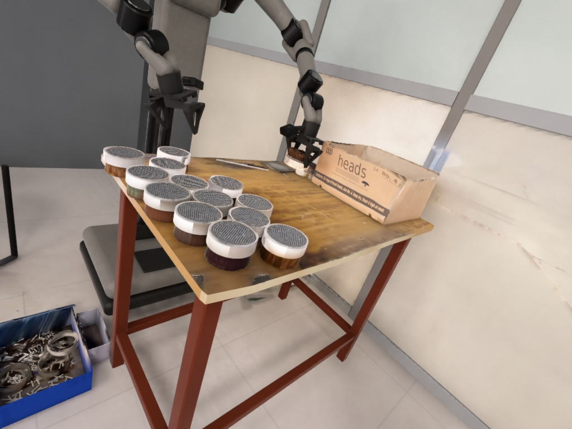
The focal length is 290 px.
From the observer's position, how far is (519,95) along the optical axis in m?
1.036

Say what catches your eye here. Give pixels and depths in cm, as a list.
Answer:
- brown cardboard box (395, 180): 85.0 cm
- blue bin (57, 319): 107.0 cm

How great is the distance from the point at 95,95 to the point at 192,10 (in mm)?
1630

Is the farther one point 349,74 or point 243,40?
point 243,40

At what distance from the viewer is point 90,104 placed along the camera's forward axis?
7.051 ft

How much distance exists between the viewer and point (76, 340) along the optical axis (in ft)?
3.442

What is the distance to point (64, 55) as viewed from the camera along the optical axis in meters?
1.926

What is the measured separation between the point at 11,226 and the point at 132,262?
82.7 centimetres

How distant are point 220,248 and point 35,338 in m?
1.053

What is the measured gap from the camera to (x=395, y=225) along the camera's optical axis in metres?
0.928

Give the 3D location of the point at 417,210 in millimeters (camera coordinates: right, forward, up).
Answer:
(464, 1017, 13)

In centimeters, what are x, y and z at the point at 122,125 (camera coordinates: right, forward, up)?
(-133.8, 235.2, 72.3)

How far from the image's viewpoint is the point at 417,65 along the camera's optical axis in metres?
1.278

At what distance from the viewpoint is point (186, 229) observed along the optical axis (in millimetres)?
491

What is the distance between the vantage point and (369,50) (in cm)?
143.4

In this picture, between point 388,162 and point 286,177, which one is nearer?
point 286,177

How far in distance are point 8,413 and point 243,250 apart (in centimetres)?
90.0

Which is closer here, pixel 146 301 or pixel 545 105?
pixel 545 105
